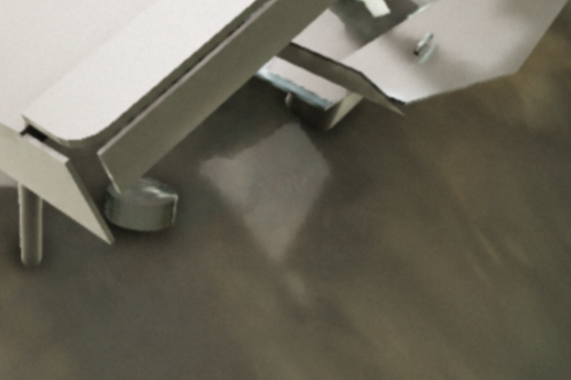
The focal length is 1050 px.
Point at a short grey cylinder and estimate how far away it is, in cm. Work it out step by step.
Location: (140, 204)
Opposite edges: (106, 201), (176, 207)
Size in pixels = sqrt((176 - 106)^2 + (207 - 201)^2) = 70 px
Real size ≈ 3.4 cm
Depth = focal length * real size / size in pixels = 1050 * 3.4 / 70 = 51.0 cm
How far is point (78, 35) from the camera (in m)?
0.402
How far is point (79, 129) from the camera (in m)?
0.350
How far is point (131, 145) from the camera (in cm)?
35.3
